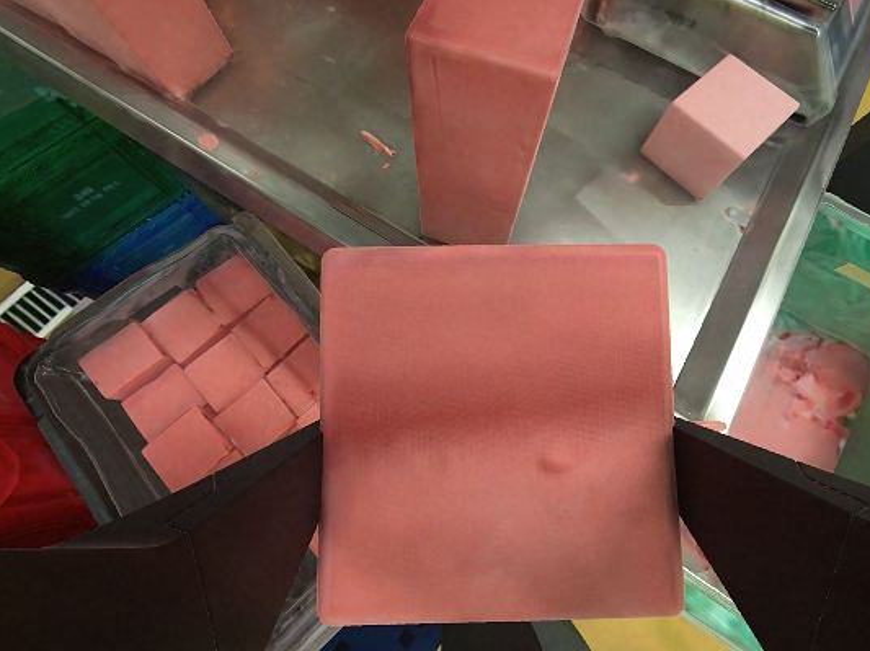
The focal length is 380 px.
[request] Can you estimate how wide the pink block @ (475, 454) actually is? Tell me briefly.
[reply] Just about 8.3 cm.
[request] Which one is more distant from the lens: the container @ (128, 487) or the pink block @ (475, 454)? Tell me briefly.
[reply] The container, by depth.
[request] what is distance between the container @ (128, 487) and the pink block @ (475, 454)
Tell me briefly.
[reply] About 61.8 cm, straight-line.
